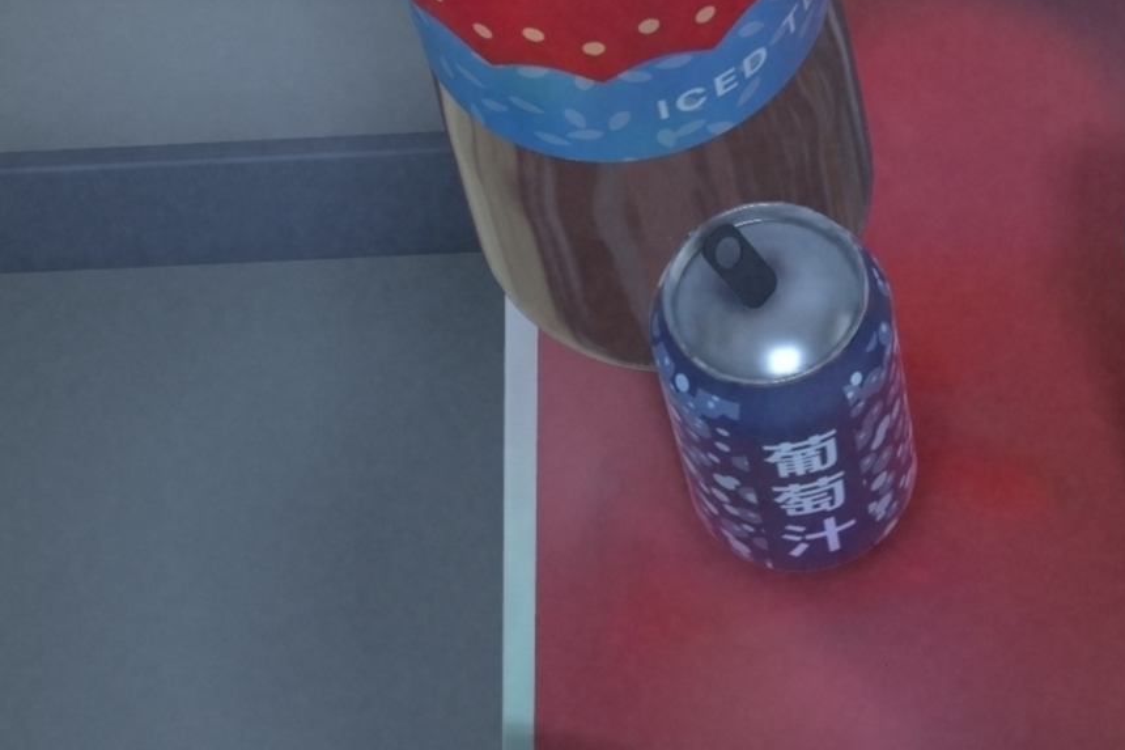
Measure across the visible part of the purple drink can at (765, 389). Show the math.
Actual size ≈ 6.3 cm
Opposite edges: (667, 406), (902, 367)
Size in pixels = √((902 − 667)² + (406 − 367)²) = 238 px
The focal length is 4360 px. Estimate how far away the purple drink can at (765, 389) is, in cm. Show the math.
Distance from the camera = focal length × actual size / size in pixels = 4360 × 6.3 / 238 = 115.4 cm
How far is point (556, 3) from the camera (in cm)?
105.9
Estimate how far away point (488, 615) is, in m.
2.038
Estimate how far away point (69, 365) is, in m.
2.126
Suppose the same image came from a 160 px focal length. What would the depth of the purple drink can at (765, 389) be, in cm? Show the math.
Distance from the camera = focal length × actual size / size in pixels = 160 × 6.3 / 238 = 4.2 cm
